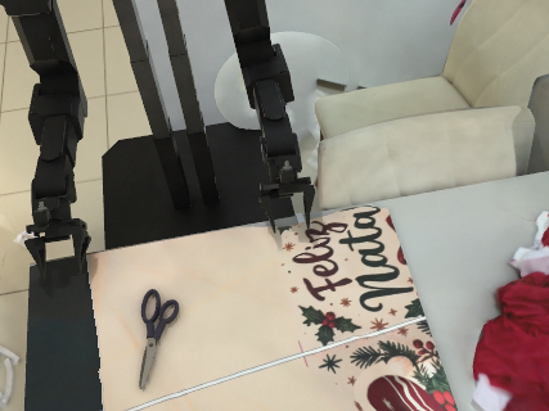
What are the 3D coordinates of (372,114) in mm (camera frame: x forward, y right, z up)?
(1921, 297, 276)

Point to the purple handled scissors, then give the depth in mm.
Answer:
(152, 341), 1217 mm

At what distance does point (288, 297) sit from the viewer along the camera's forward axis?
4.156ft

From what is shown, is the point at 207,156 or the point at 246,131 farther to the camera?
the point at 246,131

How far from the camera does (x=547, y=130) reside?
1415 millimetres

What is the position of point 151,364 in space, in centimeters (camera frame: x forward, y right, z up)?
(119.1, -23.1, -29.8)

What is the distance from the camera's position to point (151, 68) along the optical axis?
155.6 centimetres

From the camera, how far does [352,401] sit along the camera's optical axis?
1.14 m

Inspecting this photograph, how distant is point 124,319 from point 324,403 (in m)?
0.43

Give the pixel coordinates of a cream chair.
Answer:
[507, 131]

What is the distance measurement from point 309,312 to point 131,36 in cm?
75.6

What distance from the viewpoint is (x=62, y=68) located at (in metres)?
1.42

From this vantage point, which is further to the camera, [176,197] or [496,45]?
[176,197]

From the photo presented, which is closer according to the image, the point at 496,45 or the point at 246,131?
the point at 496,45

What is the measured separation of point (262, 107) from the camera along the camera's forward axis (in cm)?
133.9

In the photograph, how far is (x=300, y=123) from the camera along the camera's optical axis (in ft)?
7.34

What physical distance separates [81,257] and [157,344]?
230mm

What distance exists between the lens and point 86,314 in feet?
4.16

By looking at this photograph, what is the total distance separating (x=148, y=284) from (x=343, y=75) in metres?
1.13
